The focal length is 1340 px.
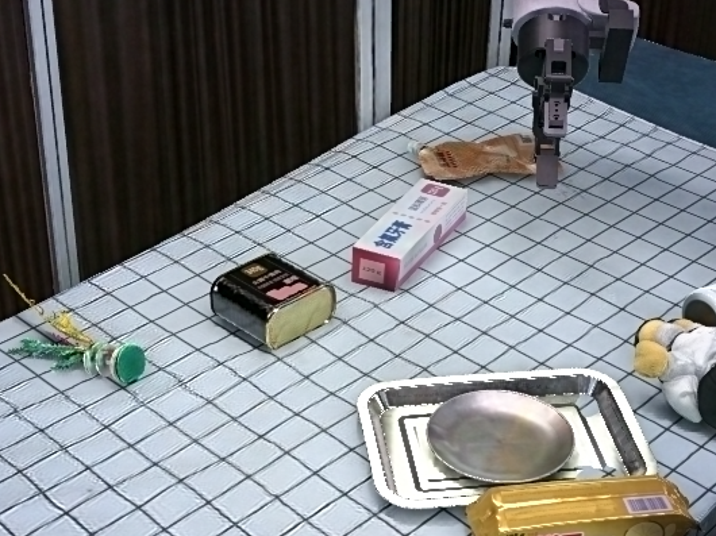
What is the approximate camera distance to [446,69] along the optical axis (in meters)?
2.034

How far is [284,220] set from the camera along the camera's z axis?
1559mm

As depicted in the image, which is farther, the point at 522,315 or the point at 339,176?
the point at 339,176

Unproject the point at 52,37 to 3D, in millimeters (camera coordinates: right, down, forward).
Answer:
(-330, -249, 1457)

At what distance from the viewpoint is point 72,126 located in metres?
1.529

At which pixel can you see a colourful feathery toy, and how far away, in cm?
(107, 361), 129.2 cm

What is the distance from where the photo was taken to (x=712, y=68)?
77.29 inches

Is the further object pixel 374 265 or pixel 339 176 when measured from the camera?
pixel 339 176

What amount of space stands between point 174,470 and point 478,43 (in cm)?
116.6

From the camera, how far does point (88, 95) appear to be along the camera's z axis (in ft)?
5.000

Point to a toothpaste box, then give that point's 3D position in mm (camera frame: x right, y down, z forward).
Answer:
[427, 224], at (76, -47, 1475)

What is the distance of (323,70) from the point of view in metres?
1.740

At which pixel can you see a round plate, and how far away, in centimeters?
(539, 432), 122.1 centimeters

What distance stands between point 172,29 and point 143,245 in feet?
0.899

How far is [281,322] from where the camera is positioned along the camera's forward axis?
52.19 inches

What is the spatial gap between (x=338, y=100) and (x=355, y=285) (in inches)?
16.20

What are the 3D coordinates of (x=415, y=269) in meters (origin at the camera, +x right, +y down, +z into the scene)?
(0.063, 0.002, 1.465)

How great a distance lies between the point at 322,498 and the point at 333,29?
0.763m

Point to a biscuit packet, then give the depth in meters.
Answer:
(534, 523), 1.062 meters

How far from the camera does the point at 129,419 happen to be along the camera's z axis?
123.8 cm

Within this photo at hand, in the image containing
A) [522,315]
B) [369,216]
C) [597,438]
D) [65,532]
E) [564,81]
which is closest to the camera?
[65,532]
